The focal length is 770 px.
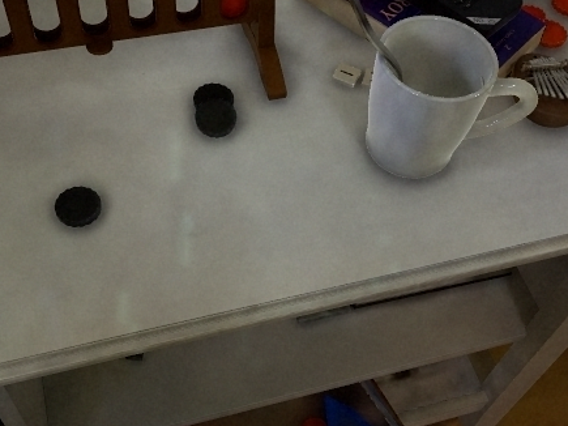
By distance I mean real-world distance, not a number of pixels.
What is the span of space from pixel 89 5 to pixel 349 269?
333 millimetres

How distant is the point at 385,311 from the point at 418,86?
13.96 inches

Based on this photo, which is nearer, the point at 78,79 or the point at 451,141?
the point at 451,141

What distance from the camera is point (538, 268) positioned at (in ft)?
2.89

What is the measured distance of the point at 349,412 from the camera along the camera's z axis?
2.998 feet

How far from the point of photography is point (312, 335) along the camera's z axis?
33.63 inches

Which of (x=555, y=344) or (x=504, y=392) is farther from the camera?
(x=504, y=392)

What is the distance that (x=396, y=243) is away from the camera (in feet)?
1.81

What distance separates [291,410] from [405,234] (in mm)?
444

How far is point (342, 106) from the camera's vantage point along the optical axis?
2.037 feet

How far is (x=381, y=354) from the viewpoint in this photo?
33.38 inches

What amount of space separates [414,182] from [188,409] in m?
0.37

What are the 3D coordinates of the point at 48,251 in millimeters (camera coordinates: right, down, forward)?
(-161, 26, 523)

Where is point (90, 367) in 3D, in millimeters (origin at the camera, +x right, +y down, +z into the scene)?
(-205, 164, 811)

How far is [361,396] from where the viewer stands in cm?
94.9

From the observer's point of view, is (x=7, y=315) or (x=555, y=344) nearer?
(x=7, y=315)

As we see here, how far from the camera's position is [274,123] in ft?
1.99

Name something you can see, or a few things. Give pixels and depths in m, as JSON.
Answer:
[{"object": "brown game rack", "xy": [95, 39], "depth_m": 0.569}, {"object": "white mug", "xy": [434, 84], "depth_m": 0.588}]
